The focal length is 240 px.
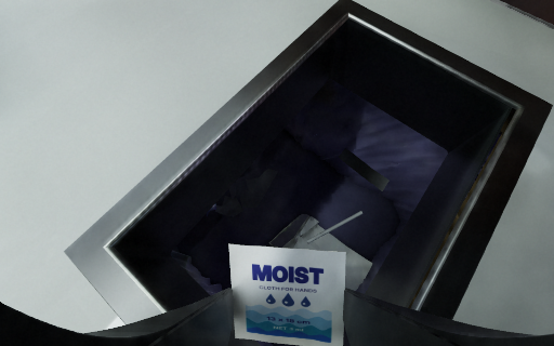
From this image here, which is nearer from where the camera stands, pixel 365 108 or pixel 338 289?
pixel 338 289

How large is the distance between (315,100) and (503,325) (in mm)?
378

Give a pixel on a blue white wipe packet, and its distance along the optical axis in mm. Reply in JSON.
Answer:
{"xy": [262, 288], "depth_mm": 105}

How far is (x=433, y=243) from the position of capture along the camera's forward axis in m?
0.148

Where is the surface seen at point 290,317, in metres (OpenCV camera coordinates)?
(0.006, 0.066, 0.108)

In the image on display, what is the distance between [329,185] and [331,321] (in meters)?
0.436

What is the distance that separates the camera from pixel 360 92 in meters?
0.267

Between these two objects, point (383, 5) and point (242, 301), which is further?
point (383, 5)

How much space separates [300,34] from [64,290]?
0.780 ft

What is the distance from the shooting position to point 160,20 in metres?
0.206

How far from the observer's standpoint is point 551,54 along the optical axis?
0.197 metres

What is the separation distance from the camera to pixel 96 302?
0.418ft

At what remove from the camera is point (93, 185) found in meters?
0.151

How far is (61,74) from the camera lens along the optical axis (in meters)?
0.183

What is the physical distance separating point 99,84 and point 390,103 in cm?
26.4

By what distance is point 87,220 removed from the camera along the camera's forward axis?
5.64 inches

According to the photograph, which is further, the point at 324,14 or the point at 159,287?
the point at 324,14

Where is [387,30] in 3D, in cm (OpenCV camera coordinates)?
(9.4, -12.1, 20.2)
